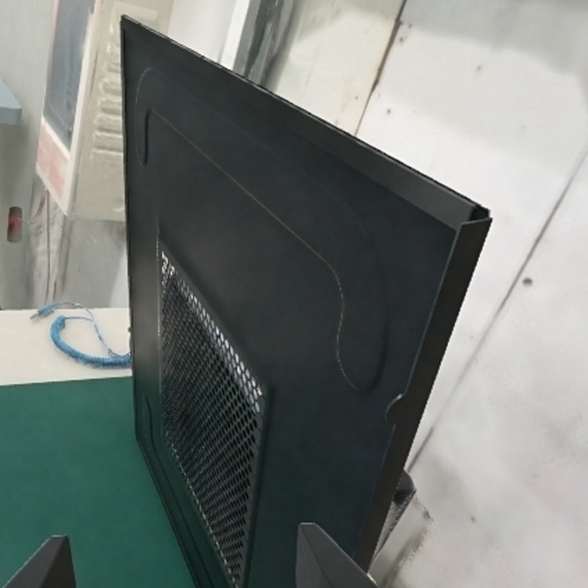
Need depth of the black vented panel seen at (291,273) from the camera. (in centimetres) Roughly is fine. 23
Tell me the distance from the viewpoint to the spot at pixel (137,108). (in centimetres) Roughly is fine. 38
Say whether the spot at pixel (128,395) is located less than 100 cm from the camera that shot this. Yes.
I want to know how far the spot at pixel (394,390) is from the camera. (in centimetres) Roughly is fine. 19
